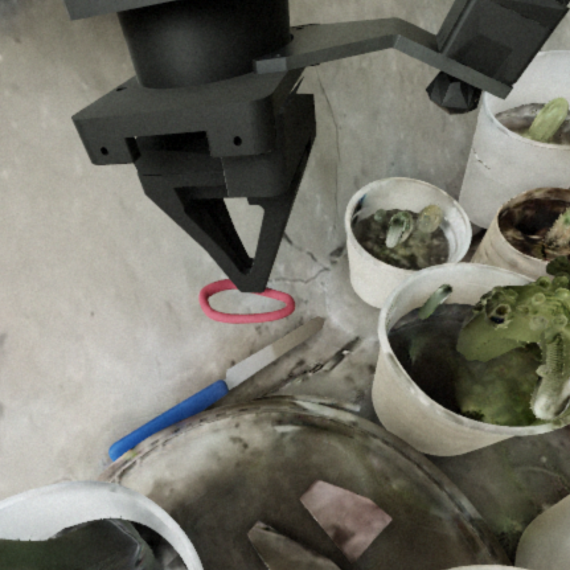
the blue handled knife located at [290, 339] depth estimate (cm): 30
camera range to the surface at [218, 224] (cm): 20
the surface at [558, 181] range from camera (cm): 34
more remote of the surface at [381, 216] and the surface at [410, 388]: surface at [381, 216]
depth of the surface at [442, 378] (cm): 23
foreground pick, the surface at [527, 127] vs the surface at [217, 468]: surface at [217, 468]
